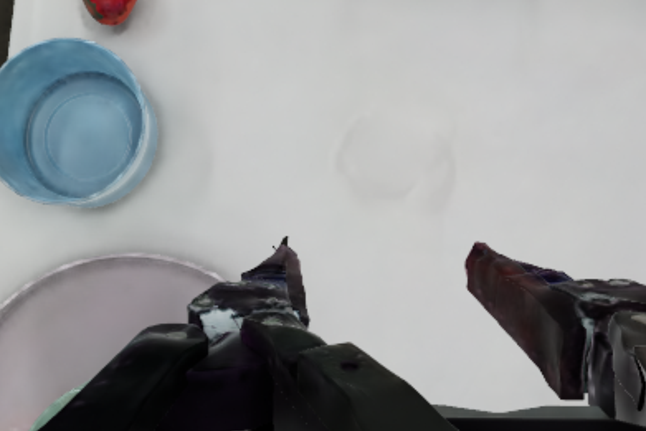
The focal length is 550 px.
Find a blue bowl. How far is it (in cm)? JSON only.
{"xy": [68, 93], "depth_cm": 42.2}
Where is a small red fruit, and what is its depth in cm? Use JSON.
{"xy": [108, 2], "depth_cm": 39.2}
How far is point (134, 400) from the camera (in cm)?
8.0
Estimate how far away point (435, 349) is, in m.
0.396
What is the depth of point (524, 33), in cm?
41.3
